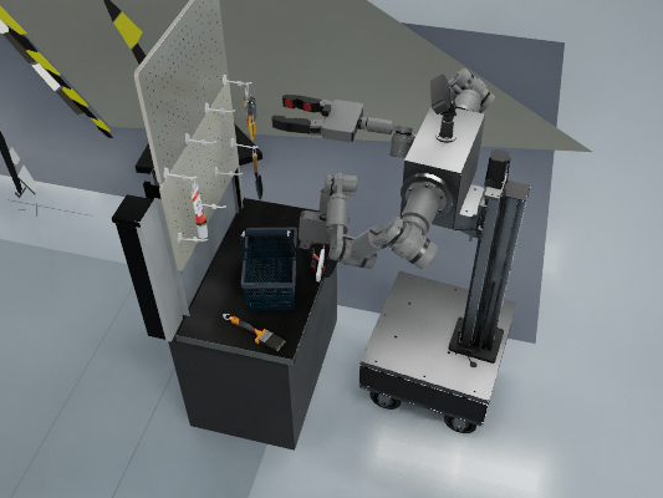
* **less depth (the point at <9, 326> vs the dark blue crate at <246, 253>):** the dark blue crate at <246, 253>
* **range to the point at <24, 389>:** 3.46 meters
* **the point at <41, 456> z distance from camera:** 3.22 meters
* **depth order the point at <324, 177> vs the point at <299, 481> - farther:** the point at <324, 177>
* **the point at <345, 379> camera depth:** 3.48 meters
